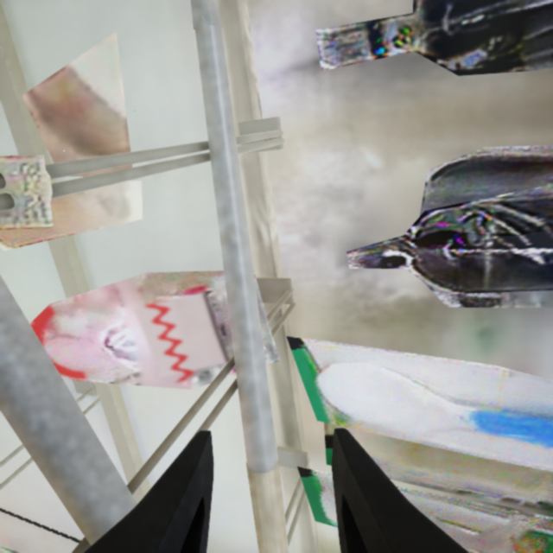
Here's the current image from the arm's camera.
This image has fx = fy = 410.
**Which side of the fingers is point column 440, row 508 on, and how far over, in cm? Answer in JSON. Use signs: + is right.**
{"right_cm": 13.2}

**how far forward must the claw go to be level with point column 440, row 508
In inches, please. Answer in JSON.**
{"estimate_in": 5.6}

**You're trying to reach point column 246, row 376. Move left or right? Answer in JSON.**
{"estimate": "left"}

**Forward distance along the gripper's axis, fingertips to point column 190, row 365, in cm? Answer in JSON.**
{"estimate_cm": 19.6}

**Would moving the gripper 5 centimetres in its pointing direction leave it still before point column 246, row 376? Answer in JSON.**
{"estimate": true}

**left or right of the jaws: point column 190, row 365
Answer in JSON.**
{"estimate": "left"}

